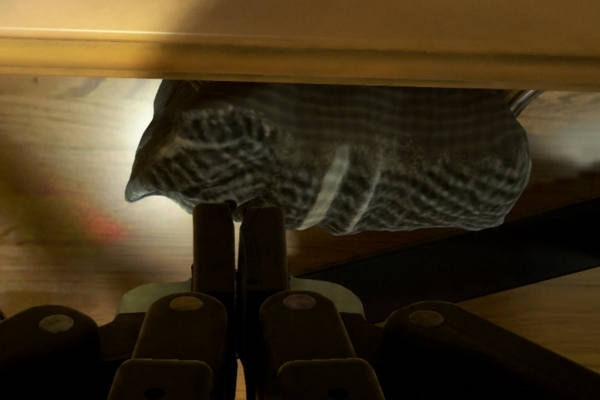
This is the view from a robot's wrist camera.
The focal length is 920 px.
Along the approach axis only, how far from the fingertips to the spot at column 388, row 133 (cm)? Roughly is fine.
5
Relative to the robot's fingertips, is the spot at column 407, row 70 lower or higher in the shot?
higher
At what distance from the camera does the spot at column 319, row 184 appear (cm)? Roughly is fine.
22
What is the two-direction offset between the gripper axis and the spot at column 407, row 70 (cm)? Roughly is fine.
right by 3, up by 4
